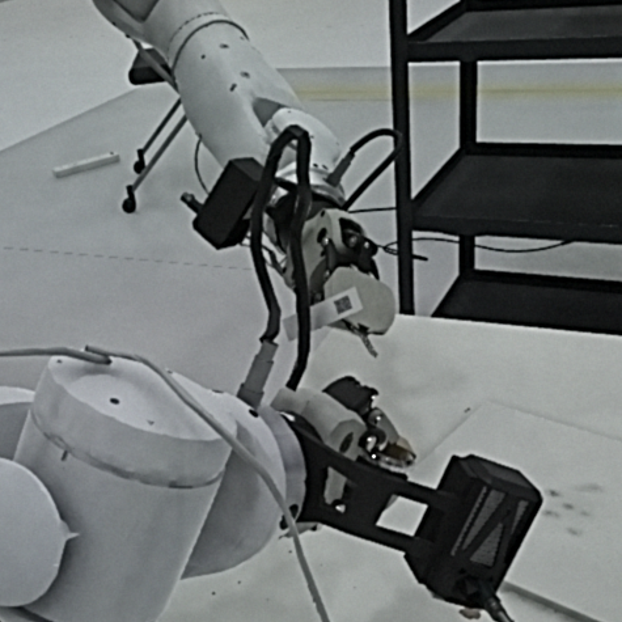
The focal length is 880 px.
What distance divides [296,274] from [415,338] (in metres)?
0.556

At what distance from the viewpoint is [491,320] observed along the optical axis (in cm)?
218.6

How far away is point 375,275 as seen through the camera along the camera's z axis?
2.317ft

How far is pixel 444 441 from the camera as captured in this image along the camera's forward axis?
0.775 meters

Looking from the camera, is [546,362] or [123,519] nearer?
[123,519]

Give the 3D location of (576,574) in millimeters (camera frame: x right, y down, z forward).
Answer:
(186, 184, 620)

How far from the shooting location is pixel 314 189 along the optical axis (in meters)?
0.768

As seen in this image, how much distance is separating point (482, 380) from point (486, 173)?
1.322 m

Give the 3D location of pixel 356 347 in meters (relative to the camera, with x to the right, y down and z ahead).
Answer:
(0.049, 0.040, 0.958)

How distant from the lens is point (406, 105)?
5.686 ft

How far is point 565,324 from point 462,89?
60.8cm

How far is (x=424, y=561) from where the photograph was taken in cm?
41.6

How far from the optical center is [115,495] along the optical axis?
294 millimetres

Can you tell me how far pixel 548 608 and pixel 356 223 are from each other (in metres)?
0.326

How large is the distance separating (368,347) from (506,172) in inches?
61.50

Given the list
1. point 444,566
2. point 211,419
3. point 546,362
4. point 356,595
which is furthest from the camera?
point 546,362

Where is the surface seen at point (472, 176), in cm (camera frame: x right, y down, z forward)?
(37.2, -31.1, 211.3)

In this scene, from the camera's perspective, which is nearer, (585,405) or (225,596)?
(225,596)

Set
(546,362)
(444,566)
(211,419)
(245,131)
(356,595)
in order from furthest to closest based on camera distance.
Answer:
1. (546,362)
2. (245,131)
3. (356,595)
4. (444,566)
5. (211,419)

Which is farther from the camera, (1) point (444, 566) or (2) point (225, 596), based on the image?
(2) point (225, 596)

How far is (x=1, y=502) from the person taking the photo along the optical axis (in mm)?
286

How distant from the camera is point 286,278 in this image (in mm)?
746

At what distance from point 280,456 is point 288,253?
1.243ft
